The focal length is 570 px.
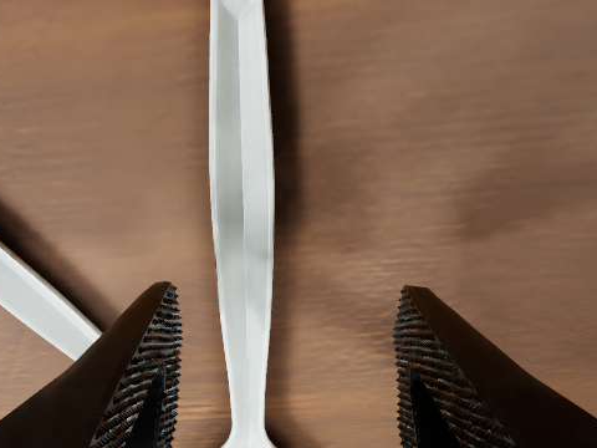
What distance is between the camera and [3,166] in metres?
0.10

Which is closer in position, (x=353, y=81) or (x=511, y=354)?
(x=353, y=81)

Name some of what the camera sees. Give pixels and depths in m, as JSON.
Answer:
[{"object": "white utensil", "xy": [235, 274], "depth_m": 0.112}]

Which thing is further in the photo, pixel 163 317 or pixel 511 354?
pixel 511 354

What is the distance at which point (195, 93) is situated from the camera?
94 mm

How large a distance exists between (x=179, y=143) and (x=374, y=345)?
0.211 ft

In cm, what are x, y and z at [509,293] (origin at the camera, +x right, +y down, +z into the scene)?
(4.4, 1.4, 12.4)

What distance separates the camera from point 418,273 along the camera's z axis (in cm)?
11.9

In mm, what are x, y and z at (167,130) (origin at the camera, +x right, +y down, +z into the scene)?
(-23, -16, 98)

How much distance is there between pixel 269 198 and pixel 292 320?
0.04 meters

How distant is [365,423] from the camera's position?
147 mm

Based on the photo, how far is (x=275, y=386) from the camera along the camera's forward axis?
137 mm

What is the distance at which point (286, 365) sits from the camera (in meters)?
0.13

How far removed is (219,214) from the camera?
4.01 inches

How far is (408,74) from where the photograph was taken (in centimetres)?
9.5

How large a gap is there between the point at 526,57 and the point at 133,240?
0.08m

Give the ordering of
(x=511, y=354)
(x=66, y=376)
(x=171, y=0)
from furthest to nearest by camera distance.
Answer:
(x=511, y=354) → (x=171, y=0) → (x=66, y=376)

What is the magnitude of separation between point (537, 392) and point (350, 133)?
0.05 meters
